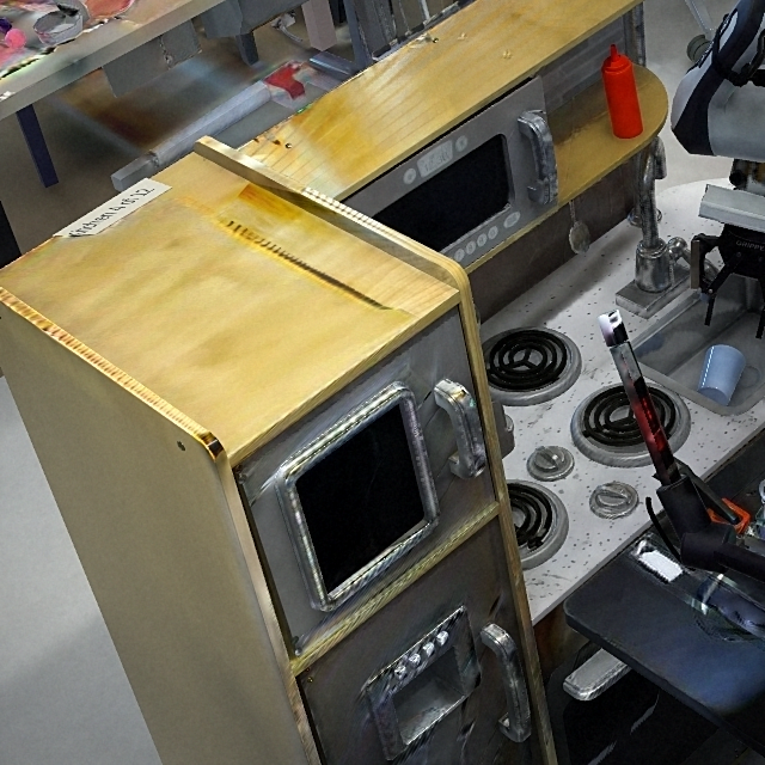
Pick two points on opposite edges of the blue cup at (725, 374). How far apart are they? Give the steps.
Physical span ≈ 4.4 cm
Opposite edges: (704, 365), (738, 380)
Span in pixels = √((738 - 704)² + (380 - 365)²) = 37 px
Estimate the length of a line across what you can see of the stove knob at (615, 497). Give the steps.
Physical span ≈ 3.8 cm
Opposite edges: (596, 497), (632, 497)
Span in pixels = 632 - 596 = 36 px
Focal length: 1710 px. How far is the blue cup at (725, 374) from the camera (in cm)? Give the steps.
Distance from the camera = focal length × physical span / span in pixels = 1710 × 4.4 / 37 = 203.4 cm
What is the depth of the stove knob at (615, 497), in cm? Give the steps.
Distance from the camera = focal length × physical span / span in pixels = 1710 × 3.8 / 36 = 180.5 cm
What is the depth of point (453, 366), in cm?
150.5
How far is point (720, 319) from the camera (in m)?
2.128
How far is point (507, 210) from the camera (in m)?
1.819
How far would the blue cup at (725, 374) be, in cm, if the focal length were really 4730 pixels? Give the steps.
Distance from the camera = focal length × physical span / span in pixels = 4730 × 4.4 / 37 = 562.5 cm
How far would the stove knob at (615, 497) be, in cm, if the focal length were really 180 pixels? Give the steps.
Distance from the camera = focal length × physical span / span in pixels = 180 × 3.8 / 36 = 19.0 cm
